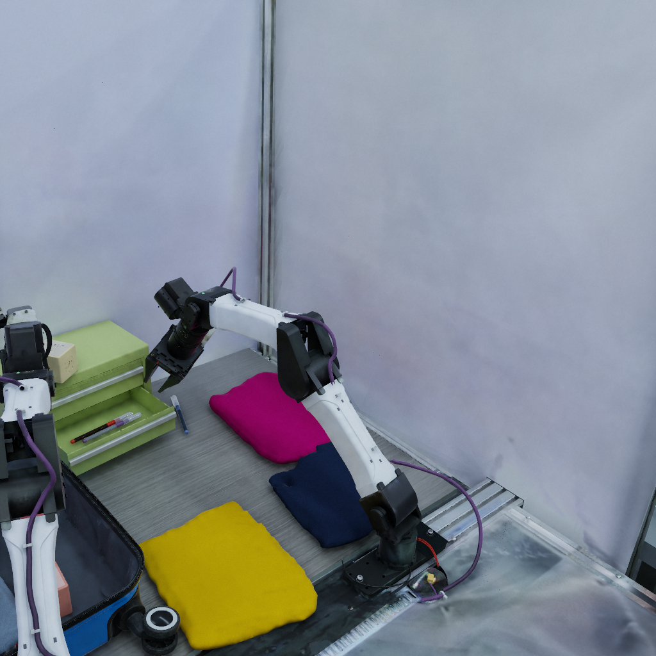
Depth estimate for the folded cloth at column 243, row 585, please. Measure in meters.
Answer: 1.22
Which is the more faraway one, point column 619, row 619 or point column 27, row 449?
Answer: point column 619, row 619
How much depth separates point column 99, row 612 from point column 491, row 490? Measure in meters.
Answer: 0.43
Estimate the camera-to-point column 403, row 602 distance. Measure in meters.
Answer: 1.25
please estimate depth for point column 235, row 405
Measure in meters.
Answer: 1.68
